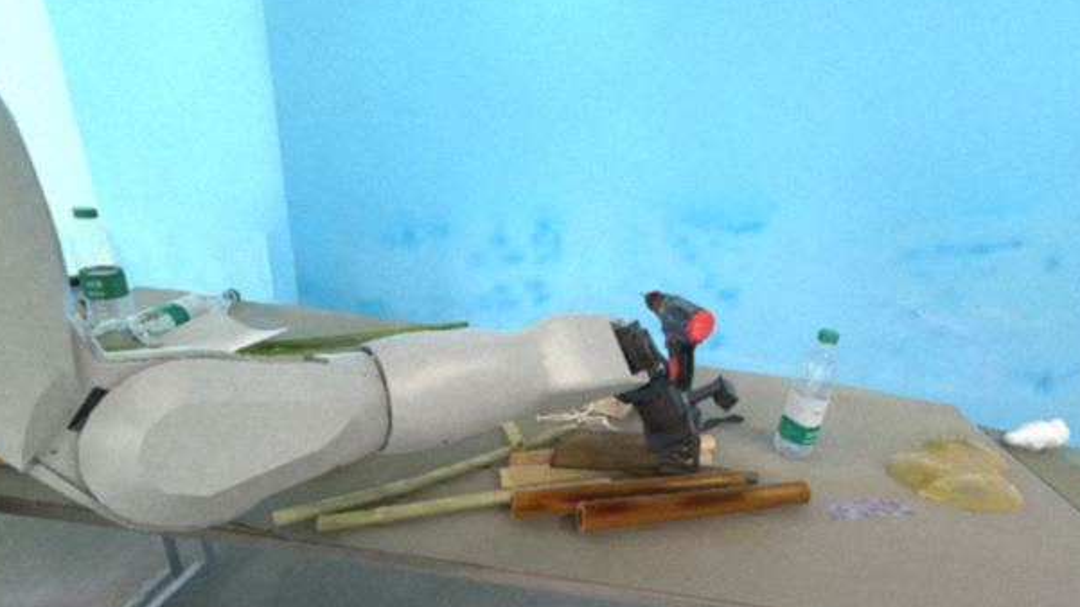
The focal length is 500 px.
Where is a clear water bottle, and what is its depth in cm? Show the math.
Location: (106, 279)
Opposite edges: (87, 219), (114, 328)
Size in pixels = √((114 - 87)² + (328 - 219)²) = 112 px
Physical size ≈ 19.9 cm
Distance from the camera = focal length · physical size / size in pixels = 500 · 19.9 / 112 = 88.8 cm
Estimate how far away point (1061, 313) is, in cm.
151.9
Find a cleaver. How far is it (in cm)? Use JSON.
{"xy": [628, 455], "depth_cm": 74.6}
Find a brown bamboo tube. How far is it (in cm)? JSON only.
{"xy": [540, 509], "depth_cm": 61.4}
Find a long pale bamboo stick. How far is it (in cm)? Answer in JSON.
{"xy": [459, 469], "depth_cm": 68.0}
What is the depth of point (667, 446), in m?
0.678
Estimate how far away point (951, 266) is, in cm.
148.7
